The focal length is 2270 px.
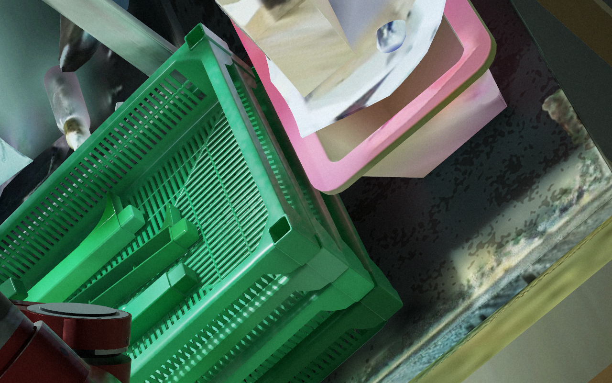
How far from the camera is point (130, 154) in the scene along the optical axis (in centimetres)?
207.0

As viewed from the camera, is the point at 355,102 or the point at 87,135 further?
the point at 87,135

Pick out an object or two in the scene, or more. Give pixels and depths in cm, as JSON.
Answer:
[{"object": "green tray", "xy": [281, 252], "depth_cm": 182.5}, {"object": "green plastic bar", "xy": [180, 283], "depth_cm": 194.7}, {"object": "spray bottle", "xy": [60, 84], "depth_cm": 217.5}]

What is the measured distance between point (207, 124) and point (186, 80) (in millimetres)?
44

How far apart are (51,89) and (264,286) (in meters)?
0.42

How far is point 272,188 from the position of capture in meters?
1.86

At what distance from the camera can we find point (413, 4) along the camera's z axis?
74.66 inches

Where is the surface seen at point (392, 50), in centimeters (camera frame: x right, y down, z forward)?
(7.2, -11.7, 188.8)

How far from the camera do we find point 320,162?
1.93 meters

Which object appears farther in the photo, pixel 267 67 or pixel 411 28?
pixel 267 67

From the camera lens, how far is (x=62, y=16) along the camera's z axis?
86.63 inches

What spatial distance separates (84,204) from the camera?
2.09 meters

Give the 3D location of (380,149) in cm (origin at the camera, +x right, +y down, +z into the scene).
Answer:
(6.2, -3.5, 188.7)

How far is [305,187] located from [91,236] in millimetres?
227

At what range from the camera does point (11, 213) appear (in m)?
2.18

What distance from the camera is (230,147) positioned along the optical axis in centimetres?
207.5

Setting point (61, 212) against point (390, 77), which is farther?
point (61, 212)

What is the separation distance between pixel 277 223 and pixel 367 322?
0.443ft
